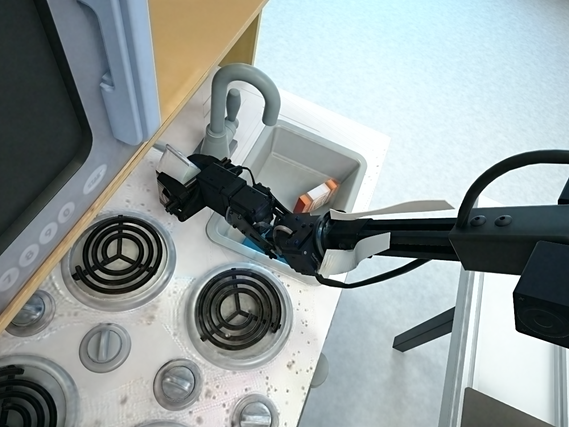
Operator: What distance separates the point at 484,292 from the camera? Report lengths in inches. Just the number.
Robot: 19.9
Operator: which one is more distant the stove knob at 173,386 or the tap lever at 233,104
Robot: tap lever
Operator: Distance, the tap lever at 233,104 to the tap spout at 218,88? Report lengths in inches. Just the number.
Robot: 3.4
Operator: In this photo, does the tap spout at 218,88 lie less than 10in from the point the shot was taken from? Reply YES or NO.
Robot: NO.
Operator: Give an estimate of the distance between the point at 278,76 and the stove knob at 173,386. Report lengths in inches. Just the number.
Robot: 55.8
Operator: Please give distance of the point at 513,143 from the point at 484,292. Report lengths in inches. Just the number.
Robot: 57.7
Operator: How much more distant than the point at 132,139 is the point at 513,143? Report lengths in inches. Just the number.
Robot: 57.2
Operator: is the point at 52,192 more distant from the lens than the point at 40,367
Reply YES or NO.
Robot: NO.
